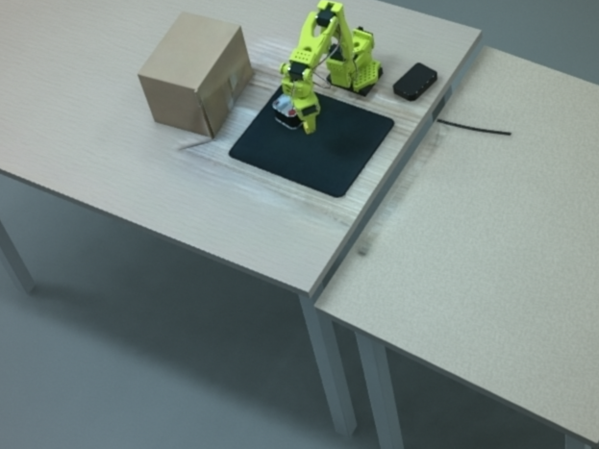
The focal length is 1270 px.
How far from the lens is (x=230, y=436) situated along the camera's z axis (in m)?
3.171

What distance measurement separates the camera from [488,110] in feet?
9.082

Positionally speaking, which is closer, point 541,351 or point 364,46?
point 541,351

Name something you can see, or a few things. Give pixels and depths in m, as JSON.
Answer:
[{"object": "brown cardboard box", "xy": [193, 93], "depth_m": 2.677}, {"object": "black mat", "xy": [340, 138], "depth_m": 2.718}]

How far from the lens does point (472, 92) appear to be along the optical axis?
110.48 inches

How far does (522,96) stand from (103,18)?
1026mm

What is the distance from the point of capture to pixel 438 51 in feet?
9.305

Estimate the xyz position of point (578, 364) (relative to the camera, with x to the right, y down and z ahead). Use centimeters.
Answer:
(51.7, 26.0, 235.2)

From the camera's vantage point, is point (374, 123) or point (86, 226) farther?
point (86, 226)

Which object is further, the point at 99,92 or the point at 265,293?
the point at 265,293

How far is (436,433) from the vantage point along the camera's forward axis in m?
3.087

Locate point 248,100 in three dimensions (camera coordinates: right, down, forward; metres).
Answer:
(-0.113, -0.275, 2.834)

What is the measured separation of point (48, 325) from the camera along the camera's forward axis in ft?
11.376

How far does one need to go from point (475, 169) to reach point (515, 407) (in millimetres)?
565

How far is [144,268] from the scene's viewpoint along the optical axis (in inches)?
139.19

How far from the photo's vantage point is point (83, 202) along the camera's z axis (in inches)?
107.44

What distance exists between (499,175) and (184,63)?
0.706 m

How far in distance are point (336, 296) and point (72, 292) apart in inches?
47.85
